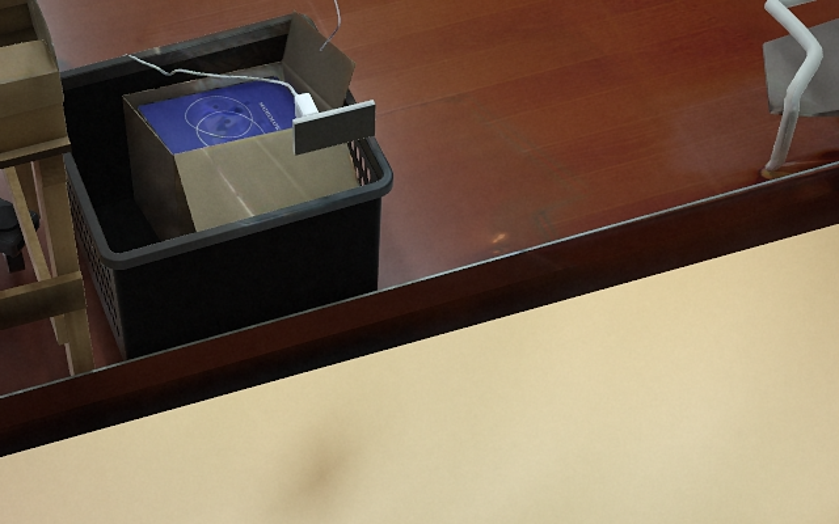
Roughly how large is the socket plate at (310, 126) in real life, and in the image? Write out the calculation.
Actual size ≈ 13.9 cm
Edge pixels: (292, 138), (374, 117)
Size in pixels = √((374 - 292)² + (138 - 117)²) = 85 px
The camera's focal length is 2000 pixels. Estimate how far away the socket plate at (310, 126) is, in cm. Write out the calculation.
Depth = focal length · actual size / size in pixels = 2000 · 13.9 / 85 = 327.1 cm
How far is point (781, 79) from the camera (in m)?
3.883
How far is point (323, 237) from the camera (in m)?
3.454
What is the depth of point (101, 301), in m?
3.644
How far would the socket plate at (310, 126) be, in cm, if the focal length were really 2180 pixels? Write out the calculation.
Depth = focal length · actual size / size in pixels = 2180 · 13.9 / 85 = 356.5 cm
